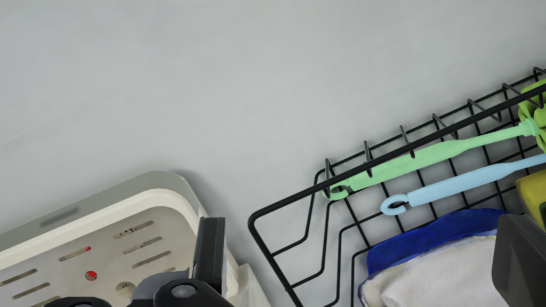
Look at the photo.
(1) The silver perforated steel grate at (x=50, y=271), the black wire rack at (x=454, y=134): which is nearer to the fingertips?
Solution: The black wire rack
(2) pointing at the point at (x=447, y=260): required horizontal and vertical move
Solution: Right 12.1 centimetres, down 14.3 centimetres
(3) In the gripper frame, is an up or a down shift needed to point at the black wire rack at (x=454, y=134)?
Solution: Down
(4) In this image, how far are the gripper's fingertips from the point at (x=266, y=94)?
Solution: 26.3 centimetres
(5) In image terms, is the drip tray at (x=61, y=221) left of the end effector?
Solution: Yep
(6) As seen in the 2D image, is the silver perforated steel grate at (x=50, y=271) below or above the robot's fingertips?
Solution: Below
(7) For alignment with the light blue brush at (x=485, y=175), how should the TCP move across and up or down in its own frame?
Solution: Right 14.6 centimetres, down 7.5 centimetres
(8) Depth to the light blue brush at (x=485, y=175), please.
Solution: 44.1 centimetres
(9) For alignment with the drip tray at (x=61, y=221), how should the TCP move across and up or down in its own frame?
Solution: Left 16.5 centimetres, down 9.8 centimetres
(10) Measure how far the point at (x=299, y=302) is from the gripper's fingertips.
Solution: 24.7 centimetres
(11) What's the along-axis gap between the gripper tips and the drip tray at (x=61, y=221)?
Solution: 23.4 centimetres
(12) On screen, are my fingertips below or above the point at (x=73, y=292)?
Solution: Above
